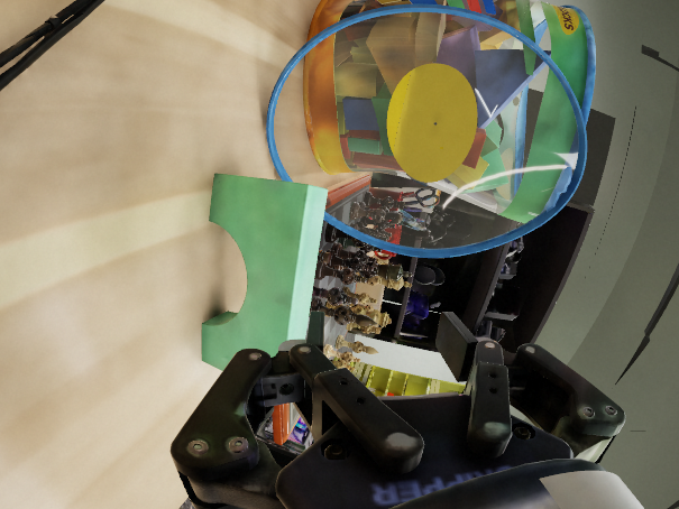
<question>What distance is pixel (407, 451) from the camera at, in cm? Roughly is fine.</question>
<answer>6 cm or so.</answer>
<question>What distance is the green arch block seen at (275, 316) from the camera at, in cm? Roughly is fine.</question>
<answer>20 cm or so.</answer>
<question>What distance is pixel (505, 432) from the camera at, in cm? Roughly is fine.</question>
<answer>6 cm or so.</answer>
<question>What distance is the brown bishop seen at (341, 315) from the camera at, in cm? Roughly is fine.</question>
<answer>40 cm or so.</answer>
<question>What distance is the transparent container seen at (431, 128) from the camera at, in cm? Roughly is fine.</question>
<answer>24 cm or so.</answer>
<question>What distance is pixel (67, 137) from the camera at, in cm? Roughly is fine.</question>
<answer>9 cm or so.</answer>
